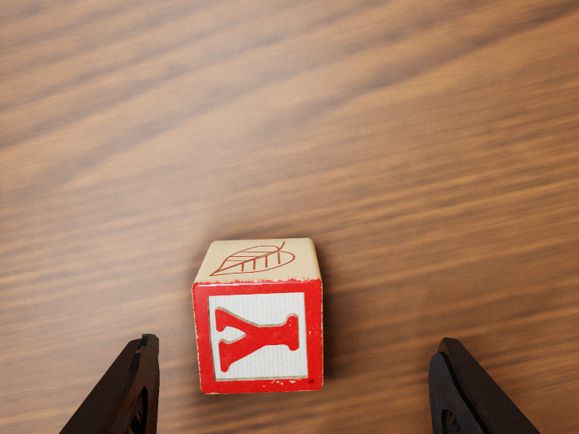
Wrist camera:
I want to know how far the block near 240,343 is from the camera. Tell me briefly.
Roughly 4.3 inches.
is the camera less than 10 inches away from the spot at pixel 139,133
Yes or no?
Yes
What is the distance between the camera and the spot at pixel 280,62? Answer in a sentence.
The camera is 4.8 inches from the spot at pixel 280,62.
